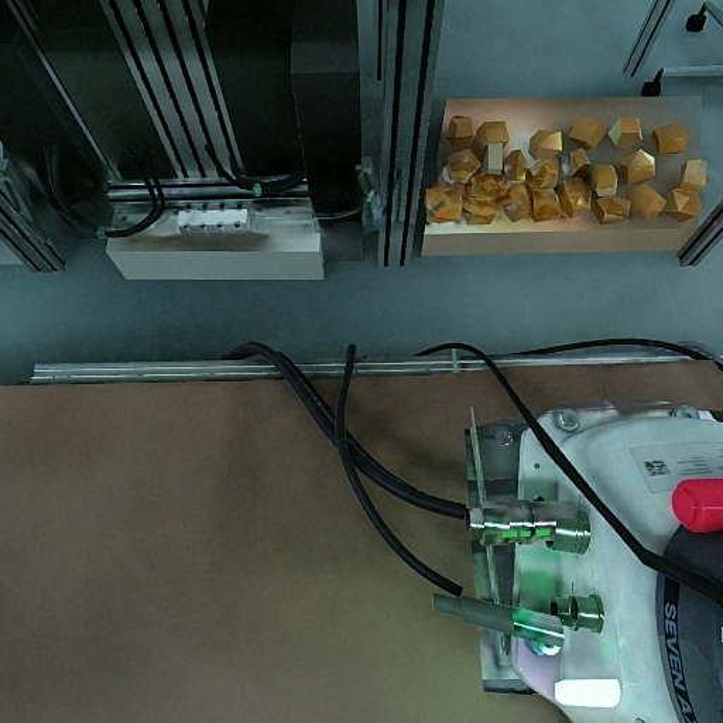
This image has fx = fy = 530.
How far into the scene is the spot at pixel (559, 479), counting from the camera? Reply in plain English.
Along the camera's viewing axis, the spot at pixel (559, 479) is 0.34 metres out.
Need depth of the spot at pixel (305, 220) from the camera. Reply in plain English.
Looking through the camera, the spot at pixel (305, 220) is about 1.26 metres away.
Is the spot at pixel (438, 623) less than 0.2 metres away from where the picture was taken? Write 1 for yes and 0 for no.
0
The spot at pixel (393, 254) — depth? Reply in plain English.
In this image, the depth of the spot at pixel (393, 254) is roughly 1.30 metres.
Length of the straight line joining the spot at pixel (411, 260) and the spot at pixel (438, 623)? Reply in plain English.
A string stretched from the spot at pixel (411, 260) to the spot at pixel (438, 623) would measure 1.11 metres.
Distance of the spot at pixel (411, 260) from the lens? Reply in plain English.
Measured from the camera, the spot at pixel (411, 260) is 1.35 metres away.
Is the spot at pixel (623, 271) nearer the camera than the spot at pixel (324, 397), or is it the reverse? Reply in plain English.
Between the spot at pixel (623, 271) and the spot at pixel (324, 397), the one that comes first in depth is the spot at pixel (324, 397).
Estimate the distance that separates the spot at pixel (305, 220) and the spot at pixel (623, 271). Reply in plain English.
Straight-line distance, the spot at pixel (305, 220) to the spot at pixel (623, 271): 0.79 metres.
